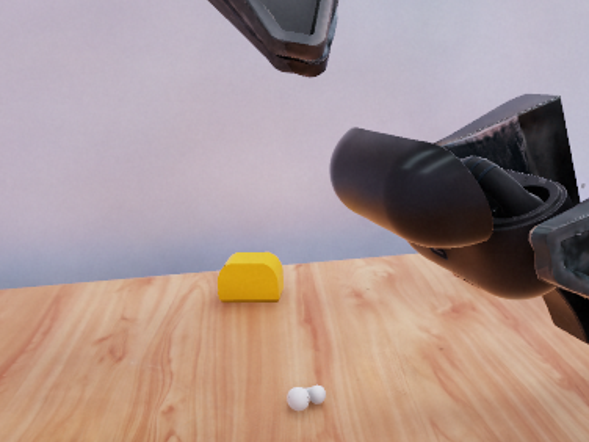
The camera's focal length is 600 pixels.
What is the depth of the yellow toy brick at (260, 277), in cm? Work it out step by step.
True size: about 6.4 cm
Edge pixels: (218, 277), (283, 277)
Apparent size = 283 - 218 = 65 px
Depth = focal length * true size / apparent size = 600 * 6.4 / 65 = 59.1 cm
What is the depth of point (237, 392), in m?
0.450
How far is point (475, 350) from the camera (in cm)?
50.7
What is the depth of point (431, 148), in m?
0.123
